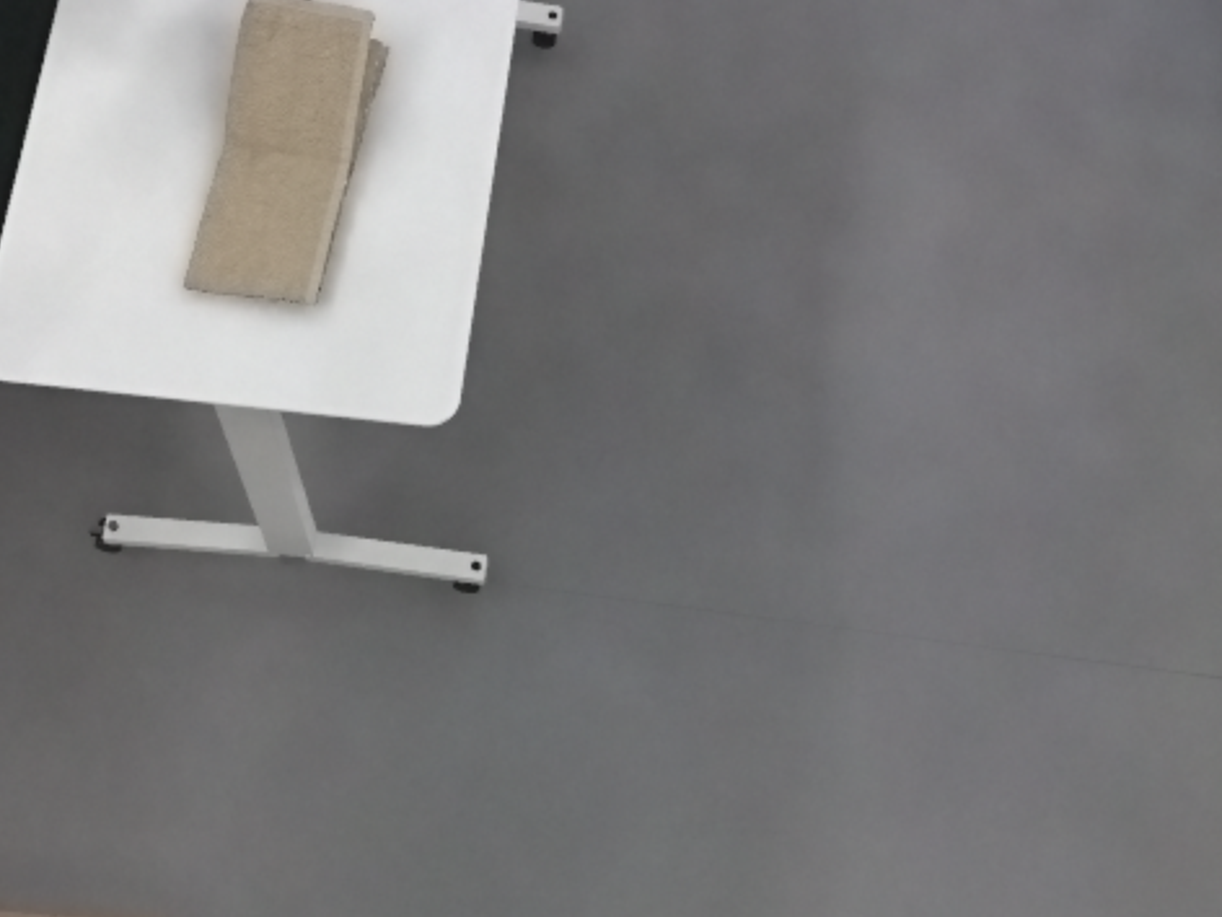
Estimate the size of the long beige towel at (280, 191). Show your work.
Actual size: about 38.4 cm
Opposite edges: (258, 294), (322, 2)
Size in pixels = sqrt((322 - 258)^2 + (294 - 2)^2) = 299 px
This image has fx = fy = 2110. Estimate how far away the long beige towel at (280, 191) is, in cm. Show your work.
Depth = focal length * actual size / size in pixels = 2110 * 38.4 / 299 = 271.0 cm
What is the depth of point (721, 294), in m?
3.515
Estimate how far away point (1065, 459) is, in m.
3.420
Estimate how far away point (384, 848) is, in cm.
316.3
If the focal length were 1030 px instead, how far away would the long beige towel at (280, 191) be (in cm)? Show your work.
Depth = focal length * actual size / size in pixels = 1030 * 38.4 / 299 = 132.3 cm
